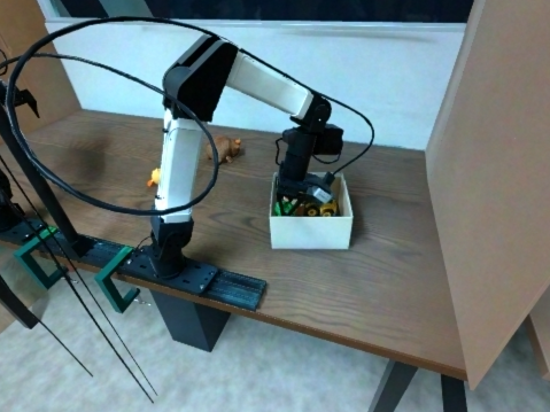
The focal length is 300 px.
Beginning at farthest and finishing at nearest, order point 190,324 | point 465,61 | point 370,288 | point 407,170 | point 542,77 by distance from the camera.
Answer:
point 190,324 → point 407,170 → point 465,61 → point 370,288 → point 542,77

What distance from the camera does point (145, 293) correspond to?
1540 millimetres

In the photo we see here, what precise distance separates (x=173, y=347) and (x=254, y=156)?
0.889 metres

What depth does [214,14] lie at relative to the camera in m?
1.096

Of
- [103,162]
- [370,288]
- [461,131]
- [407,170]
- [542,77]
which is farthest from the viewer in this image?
[103,162]

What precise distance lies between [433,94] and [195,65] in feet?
2.740

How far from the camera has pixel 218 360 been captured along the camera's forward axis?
4.130 feet

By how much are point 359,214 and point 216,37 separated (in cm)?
55.4

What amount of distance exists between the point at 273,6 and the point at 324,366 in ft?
4.431

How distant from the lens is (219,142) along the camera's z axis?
1023mm

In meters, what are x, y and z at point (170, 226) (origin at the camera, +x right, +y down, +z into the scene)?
(-0.190, 0.038, 0.559)

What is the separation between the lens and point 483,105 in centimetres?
57.2

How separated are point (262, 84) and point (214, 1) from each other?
0.783m

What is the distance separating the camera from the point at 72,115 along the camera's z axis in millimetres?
1462

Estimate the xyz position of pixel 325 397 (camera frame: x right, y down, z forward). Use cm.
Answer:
(19.1, 71.9, 113.3)

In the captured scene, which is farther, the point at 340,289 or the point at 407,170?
the point at 407,170

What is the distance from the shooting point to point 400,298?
0.606 m

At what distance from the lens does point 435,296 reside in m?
0.607

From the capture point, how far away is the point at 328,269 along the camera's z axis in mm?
674

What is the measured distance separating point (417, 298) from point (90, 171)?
1058mm

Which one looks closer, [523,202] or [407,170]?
[523,202]

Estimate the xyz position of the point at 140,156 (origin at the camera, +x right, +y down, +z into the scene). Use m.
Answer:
(-0.487, -0.179, 1.118)

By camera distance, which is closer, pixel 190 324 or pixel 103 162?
pixel 103 162
